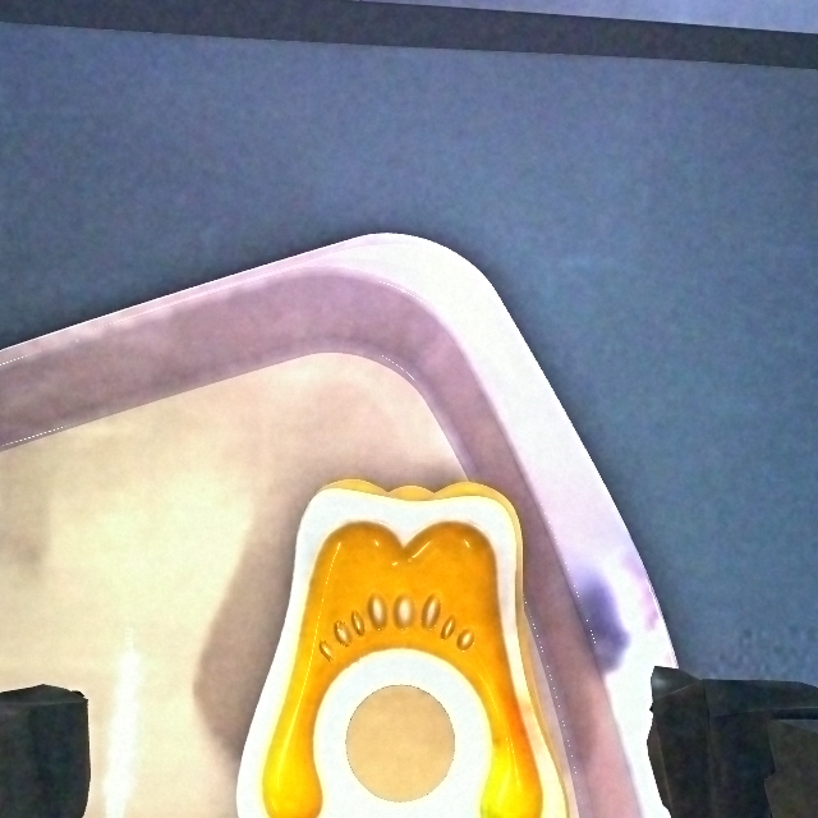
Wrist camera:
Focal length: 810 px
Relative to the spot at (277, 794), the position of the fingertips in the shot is higher.
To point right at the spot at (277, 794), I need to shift 1 in to the left and 1 in down.
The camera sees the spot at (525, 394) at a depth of 5 in.
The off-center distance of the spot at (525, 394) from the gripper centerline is 1 in to the right.
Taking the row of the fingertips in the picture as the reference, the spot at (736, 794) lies below it.
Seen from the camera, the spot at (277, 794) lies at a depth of 5 in.
